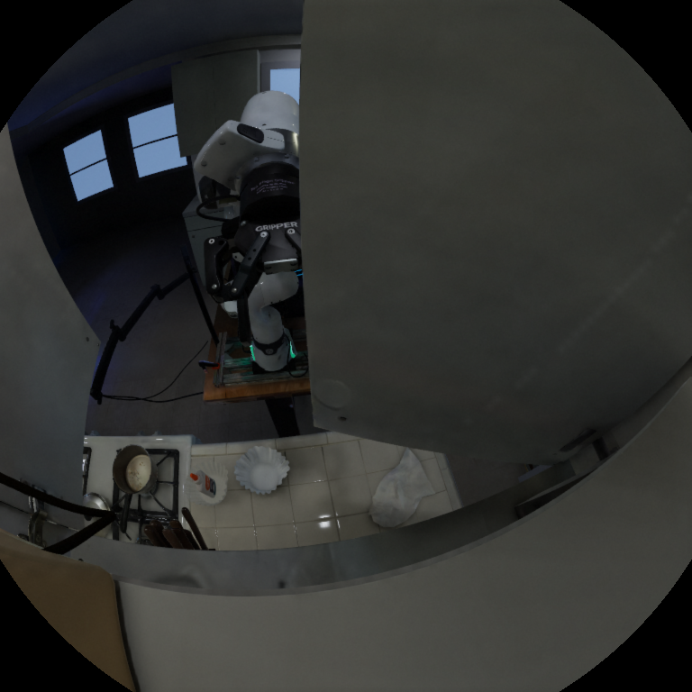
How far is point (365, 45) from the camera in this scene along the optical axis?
73 mm

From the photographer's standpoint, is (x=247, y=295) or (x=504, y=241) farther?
(x=247, y=295)

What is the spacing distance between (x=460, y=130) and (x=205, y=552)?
40.6cm

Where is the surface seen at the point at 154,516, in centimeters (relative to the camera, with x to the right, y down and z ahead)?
(-56.7, 50.5, 58.3)

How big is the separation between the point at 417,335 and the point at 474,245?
0.080 meters

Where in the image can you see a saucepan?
(132, 459)

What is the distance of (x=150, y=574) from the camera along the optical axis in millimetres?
186

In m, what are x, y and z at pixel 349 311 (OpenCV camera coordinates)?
(0.002, -0.024, 0.197)

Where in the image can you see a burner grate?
(160,514)

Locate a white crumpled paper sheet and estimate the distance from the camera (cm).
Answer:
(405,499), 68.8 cm

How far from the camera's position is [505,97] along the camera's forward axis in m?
0.076

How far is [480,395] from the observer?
0.232 metres

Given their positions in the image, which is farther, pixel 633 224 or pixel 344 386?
pixel 344 386

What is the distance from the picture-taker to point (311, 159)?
4.84 inches

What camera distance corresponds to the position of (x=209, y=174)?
0.733ft

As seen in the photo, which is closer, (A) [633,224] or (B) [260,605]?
(B) [260,605]

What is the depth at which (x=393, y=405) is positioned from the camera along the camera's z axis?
0.275 m

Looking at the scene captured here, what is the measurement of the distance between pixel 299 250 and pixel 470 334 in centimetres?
15.7

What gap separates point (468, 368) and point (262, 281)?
2.278ft

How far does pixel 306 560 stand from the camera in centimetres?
23.1
